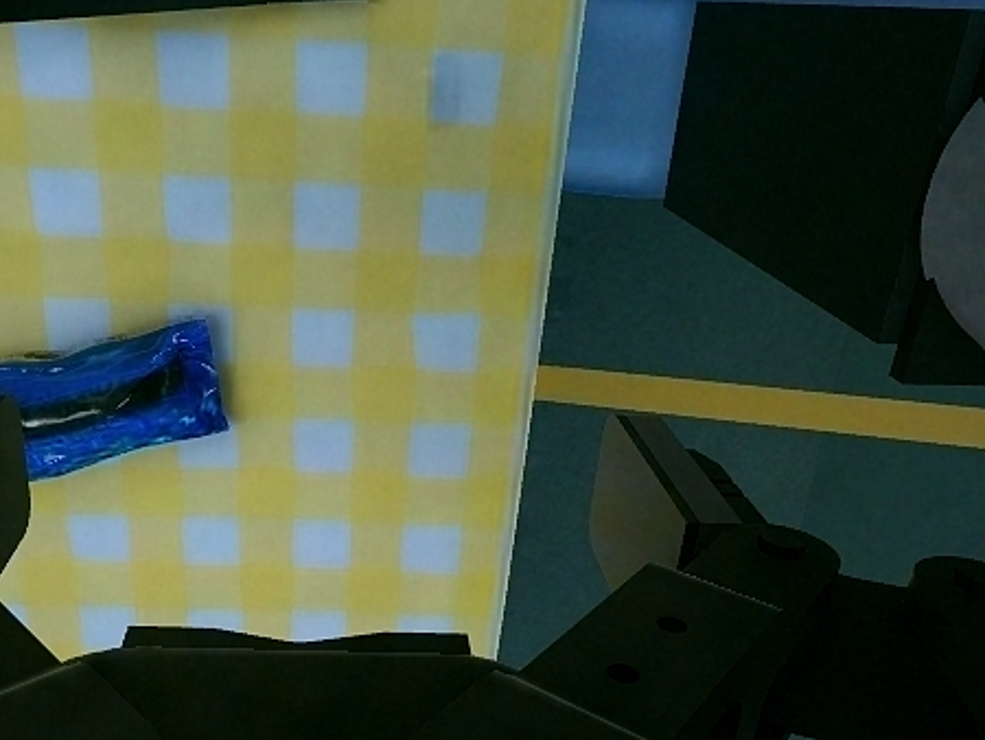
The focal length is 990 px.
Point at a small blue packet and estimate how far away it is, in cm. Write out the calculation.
Pixel: (123, 414)
Edge pixels: (69, 354), (94, 463)
Span in pixels = sqrt((94 - 69)**2 + (463 - 354)**2) = 112 px
True span ~ 4.9 cm
Distance from the camera = focal length * true span / span in pixels = 990 * 4.9 / 112 = 43.3 cm
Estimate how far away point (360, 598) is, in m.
0.513
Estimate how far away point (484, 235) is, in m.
0.429
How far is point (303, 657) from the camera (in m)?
0.085
